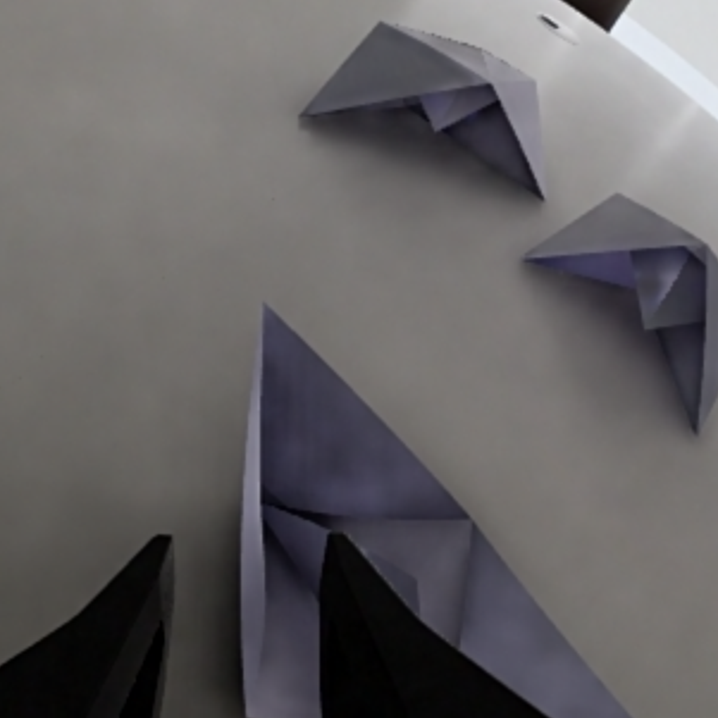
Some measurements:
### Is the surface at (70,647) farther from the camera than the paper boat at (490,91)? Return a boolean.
false

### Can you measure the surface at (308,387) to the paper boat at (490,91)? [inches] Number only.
10

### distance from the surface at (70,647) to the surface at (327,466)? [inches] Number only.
5

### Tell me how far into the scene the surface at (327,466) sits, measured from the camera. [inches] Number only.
8

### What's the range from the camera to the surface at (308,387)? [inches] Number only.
7

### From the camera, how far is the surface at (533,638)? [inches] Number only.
7

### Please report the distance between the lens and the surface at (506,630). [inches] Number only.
7

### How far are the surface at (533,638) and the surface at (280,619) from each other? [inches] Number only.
3

